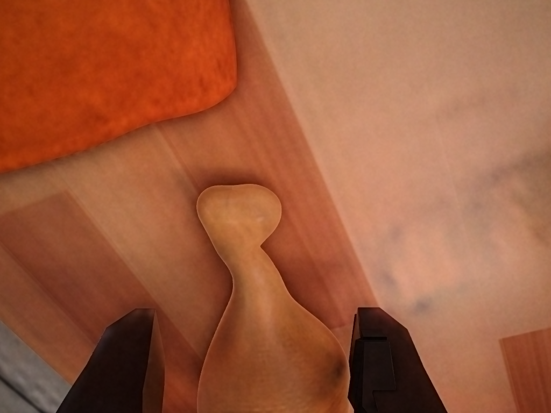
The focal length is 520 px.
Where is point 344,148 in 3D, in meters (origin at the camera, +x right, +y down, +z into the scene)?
(0.016, -0.014, 0.121)

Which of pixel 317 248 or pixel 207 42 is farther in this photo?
pixel 317 248

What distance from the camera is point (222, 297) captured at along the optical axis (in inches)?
5.95

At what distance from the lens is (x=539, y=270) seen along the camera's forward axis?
14.2cm

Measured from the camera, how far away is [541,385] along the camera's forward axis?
17.3 cm

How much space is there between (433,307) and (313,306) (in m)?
0.035

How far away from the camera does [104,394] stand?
0.107 m

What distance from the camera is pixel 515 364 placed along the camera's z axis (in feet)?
0.547

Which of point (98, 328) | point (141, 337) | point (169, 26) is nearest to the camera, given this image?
point (169, 26)

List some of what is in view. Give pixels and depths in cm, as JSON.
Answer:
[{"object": "drumstick", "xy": [298, 374], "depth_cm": 13.3}]

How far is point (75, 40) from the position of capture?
99 mm

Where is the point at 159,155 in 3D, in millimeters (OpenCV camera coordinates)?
(-28, -12, 123)

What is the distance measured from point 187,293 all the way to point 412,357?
0.066 metres

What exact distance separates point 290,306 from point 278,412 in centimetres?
2.9

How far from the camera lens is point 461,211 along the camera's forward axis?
13.1 cm

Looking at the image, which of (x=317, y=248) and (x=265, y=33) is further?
(x=317, y=248)

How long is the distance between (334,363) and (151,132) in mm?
77

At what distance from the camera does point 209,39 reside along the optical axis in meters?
0.101
